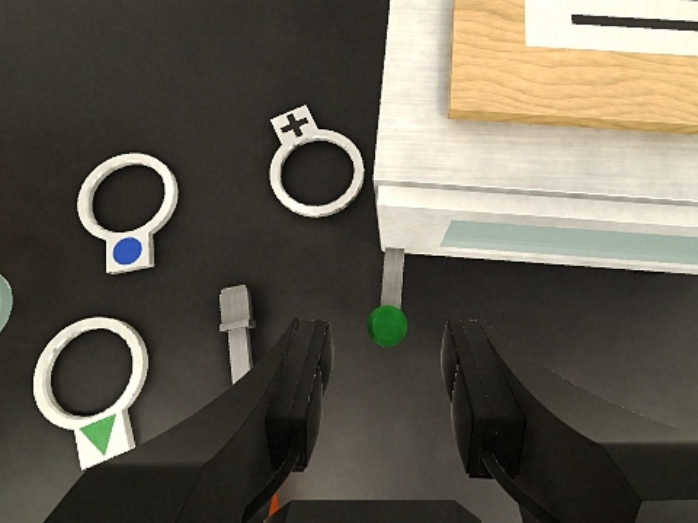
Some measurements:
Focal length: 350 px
[INFO] pixel column 293, row 54 camera distance: 0.265 m
[INFO] camera range gap the cross tag at column 291, row 122 over the oven at column 451, row 176: 0.120 m
[INFO] sensor-to-pixel column 182, row 448 distance: 0.064 m
[INFO] the triangle tag at column 101, row 433 camera distance: 0.210 m
